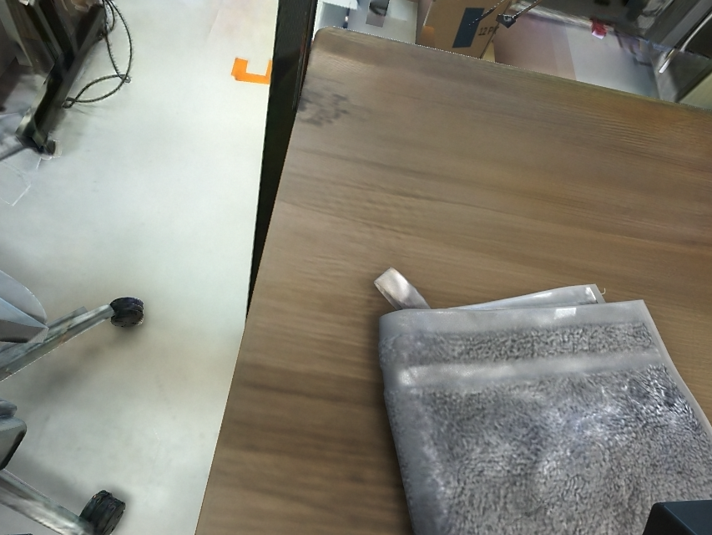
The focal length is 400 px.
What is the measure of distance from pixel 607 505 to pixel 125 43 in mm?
1580

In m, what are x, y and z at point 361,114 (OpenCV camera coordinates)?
(0.003, -0.118, 0.310)

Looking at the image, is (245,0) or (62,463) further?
(245,0)

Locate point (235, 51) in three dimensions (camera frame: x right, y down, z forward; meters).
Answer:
(-0.401, -0.716, 1.317)

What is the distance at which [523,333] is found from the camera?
228mm

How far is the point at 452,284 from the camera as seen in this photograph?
0.259 meters

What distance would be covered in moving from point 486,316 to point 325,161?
0.490ft

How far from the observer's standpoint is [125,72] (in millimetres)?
1194

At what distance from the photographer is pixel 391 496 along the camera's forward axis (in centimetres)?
20.0

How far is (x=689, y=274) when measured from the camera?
300mm

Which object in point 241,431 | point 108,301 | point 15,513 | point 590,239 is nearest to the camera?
point 241,431

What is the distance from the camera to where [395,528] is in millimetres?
194

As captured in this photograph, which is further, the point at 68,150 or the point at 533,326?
the point at 68,150

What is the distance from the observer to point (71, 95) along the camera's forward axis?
1120 millimetres

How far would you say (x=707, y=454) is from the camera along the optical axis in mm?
218

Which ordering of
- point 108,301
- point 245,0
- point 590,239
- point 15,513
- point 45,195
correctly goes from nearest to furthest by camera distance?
point 590,239 → point 15,513 → point 108,301 → point 45,195 → point 245,0

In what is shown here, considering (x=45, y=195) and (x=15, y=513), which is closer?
(x=15, y=513)

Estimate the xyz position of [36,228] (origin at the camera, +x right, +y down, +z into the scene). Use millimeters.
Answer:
(-774, -94, 935)

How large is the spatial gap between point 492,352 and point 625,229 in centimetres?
16.9

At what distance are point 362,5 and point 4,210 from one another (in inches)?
54.13

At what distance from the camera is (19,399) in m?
0.779

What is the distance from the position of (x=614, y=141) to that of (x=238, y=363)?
0.348m

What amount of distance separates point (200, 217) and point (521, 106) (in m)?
0.874
